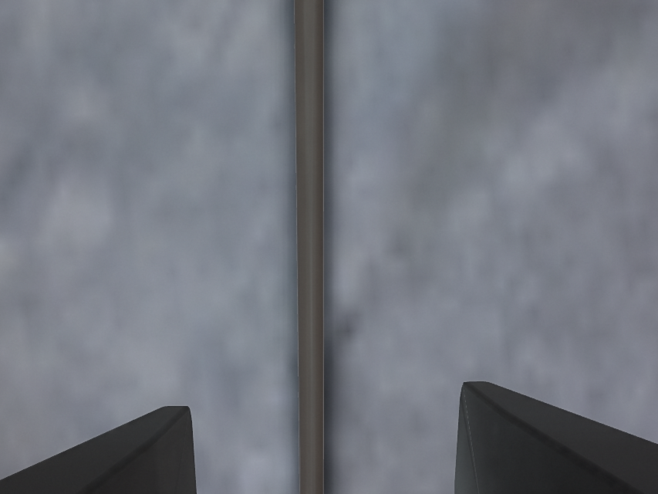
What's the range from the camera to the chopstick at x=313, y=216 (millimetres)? 145 millimetres.
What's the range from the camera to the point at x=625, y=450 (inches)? 1.9 inches.
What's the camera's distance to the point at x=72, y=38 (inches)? 5.9 inches.
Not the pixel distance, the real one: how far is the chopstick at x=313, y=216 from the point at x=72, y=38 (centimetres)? 5.6 centimetres.
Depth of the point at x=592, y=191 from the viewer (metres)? 0.151 metres.
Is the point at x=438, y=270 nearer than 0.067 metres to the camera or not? No.
